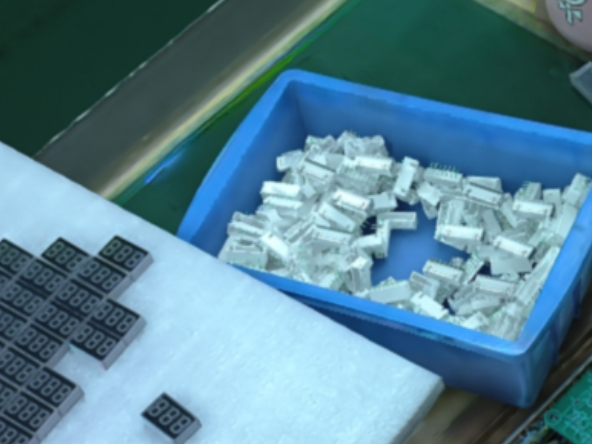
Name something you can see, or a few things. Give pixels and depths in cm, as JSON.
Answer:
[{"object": "white connector", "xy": [329, 177], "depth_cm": 96.6}, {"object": "black digit display", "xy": [180, 429], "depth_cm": 83.6}]

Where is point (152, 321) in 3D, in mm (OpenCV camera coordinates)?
(-67, 47, 887)

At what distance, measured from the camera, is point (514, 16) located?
1069 millimetres

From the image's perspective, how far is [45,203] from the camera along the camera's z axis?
3.109ft

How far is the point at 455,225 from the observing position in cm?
94.2

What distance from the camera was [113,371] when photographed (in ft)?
2.867

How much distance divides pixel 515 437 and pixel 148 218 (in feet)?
0.806

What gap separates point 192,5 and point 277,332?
1381 mm

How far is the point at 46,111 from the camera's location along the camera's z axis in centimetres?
215.2

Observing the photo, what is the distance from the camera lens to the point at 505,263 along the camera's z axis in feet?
3.088

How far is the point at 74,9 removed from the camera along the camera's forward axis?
88.45 inches

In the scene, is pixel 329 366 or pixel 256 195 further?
pixel 256 195

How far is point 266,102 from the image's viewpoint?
3.225 feet

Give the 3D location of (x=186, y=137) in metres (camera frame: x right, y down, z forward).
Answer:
(-0.061, -0.047, 1.061)

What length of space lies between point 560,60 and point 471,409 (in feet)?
0.750

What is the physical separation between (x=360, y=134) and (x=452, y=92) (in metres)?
0.072

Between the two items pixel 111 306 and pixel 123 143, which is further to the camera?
pixel 123 143

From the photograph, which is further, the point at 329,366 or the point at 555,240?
the point at 555,240
